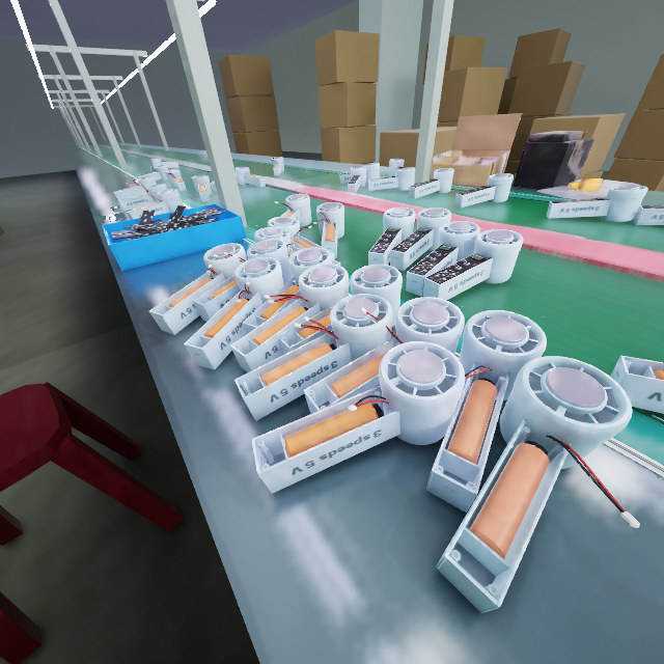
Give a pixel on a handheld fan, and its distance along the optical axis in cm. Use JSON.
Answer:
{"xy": [490, 538], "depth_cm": 14.1}

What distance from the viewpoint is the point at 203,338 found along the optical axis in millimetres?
299

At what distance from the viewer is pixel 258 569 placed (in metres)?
0.162

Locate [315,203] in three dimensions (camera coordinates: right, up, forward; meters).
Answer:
(-0.050, 0.395, 0.873)

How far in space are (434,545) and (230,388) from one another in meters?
0.205

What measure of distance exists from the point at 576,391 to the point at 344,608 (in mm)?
179

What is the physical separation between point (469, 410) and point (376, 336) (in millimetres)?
91

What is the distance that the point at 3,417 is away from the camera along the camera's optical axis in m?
0.627

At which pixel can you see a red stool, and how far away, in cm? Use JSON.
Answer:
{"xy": [35, 409], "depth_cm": 64.1}

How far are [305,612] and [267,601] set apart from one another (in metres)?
0.021

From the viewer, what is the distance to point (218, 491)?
0.198 meters

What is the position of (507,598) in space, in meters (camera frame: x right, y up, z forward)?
(0.092, -0.139, 0.147)

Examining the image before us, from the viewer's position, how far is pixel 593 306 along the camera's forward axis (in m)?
0.355

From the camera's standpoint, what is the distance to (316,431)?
0.634 ft

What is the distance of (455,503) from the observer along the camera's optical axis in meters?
0.179

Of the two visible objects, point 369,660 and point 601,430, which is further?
point 601,430

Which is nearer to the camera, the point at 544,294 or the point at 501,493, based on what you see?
the point at 501,493

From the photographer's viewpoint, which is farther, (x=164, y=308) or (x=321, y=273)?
(x=164, y=308)

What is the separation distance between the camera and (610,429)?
156 mm
